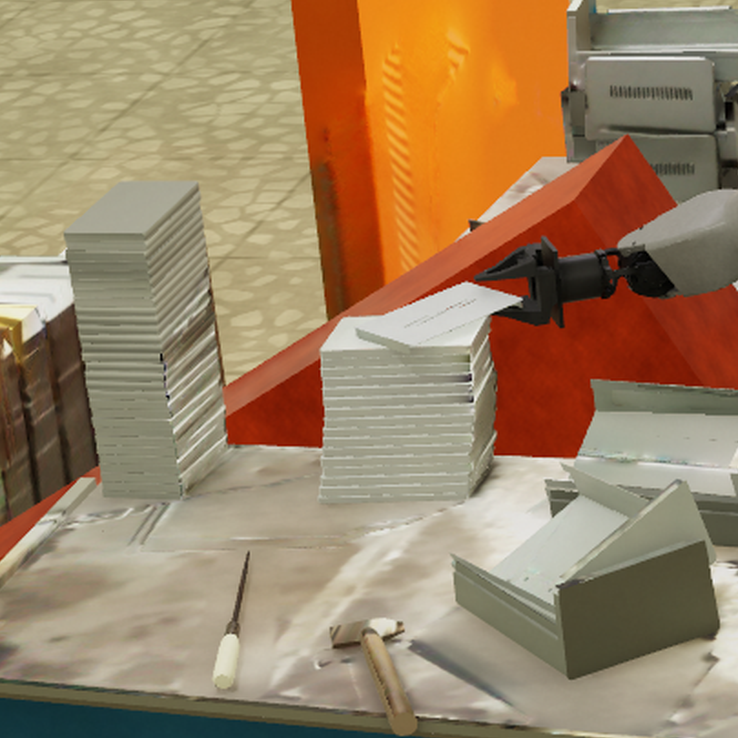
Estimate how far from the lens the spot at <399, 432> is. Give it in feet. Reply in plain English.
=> Approximately 15.8 ft.
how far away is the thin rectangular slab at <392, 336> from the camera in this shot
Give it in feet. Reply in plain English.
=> Maybe 15.7 ft.
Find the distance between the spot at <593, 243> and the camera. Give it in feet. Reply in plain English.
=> The camera is 16.6 ft from the spot at <593, 243>.
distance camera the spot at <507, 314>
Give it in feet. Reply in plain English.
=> The camera is 16.1 ft from the spot at <507, 314>.
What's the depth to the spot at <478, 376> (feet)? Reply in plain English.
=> I'd estimate 15.8 ft.
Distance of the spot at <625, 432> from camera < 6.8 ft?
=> no
